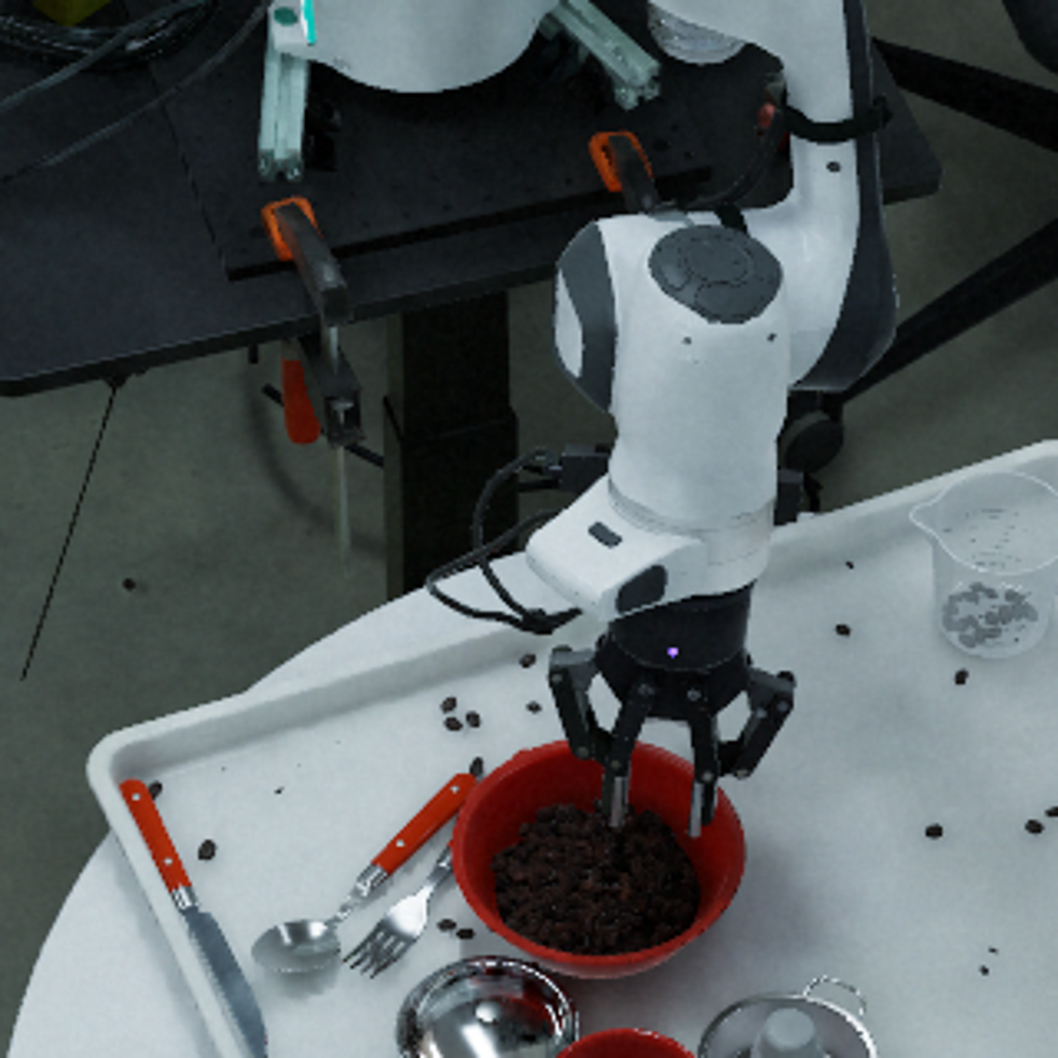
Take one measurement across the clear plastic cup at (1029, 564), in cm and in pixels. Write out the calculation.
Physical size ≈ 9.7 cm
Endpoints: (1004, 469), (1046, 627)
Size in pixels = √((1046 - 1004)² + (627 - 469)²) = 163 px
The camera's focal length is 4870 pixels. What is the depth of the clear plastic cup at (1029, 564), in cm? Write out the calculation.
Distance from the camera = focal length · physical size / size in pixels = 4870 · 9.7 / 163 = 289.8 cm
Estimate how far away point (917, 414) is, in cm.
402.1
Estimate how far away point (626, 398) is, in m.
2.495
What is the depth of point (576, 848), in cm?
275.0
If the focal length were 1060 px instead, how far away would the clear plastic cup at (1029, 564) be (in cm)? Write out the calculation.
Distance from the camera = focal length · physical size / size in pixels = 1060 · 9.7 / 163 = 63.1 cm
